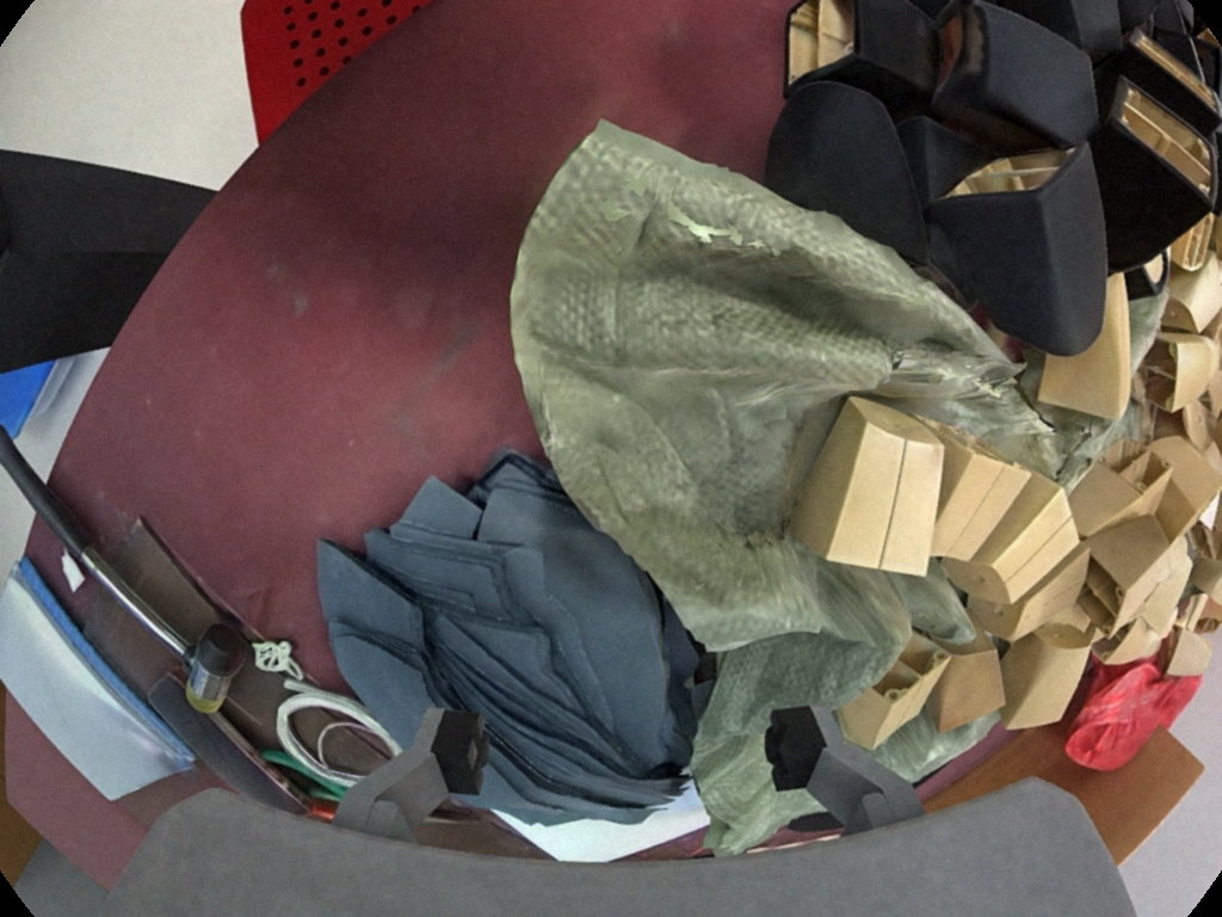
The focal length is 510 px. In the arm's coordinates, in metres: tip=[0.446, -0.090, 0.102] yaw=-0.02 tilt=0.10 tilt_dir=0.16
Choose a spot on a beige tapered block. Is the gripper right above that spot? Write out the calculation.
Beige tapered block: pixel (884, 510)
Going straight down, the gripper lands at: (596, 542)
Offset right in the picture ≈ 0.119 m
Offset up in the picture ≈ 0.026 m
Picture right, in the arm's axes = (cos(yaw), sin(yaw)) = (cos(-0.02), sin(-0.02)) = (1.000, -0.020)
Picture up, in the arm's axes = (-sin(yaw), cos(yaw)) = (0.020, 1.000)
Move = offset right × picture right + offset up × picture up = 0.119 × (1.000, -0.020) + 0.026 × (0.020, 1.000) = (0.120, 0.024) m
Goal = tip + move = (0.446, -0.090) + (0.120, 0.024) = (0.566, -0.066) m
Distance to move = √(0.120² + 0.024²) = 0.122 m
Lined up (within 0.02 m)? 0.122 ≥ 0.02, so no
